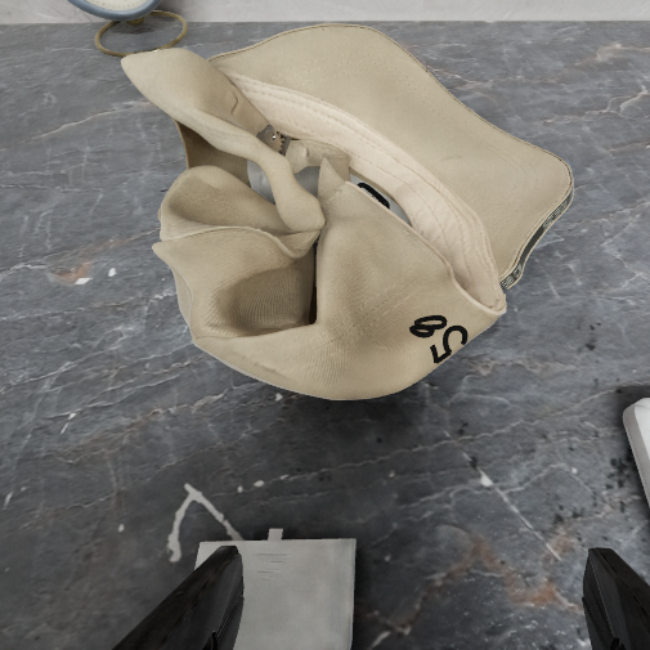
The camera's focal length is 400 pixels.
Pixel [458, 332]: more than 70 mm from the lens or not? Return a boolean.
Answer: True
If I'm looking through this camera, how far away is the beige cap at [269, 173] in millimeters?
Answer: Approx. 178 mm.
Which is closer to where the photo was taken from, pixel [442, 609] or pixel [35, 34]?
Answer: Pixel [442, 609].
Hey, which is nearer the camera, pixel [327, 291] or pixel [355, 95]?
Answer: Pixel [327, 291].
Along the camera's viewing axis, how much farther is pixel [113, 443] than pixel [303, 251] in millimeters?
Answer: Approx. 30 mm.
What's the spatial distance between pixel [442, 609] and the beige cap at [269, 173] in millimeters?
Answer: Approx. 181 mm.
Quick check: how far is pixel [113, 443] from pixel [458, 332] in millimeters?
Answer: Approx. 150 mm.
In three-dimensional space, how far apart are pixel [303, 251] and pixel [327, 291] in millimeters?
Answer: Approx. 24 mm.
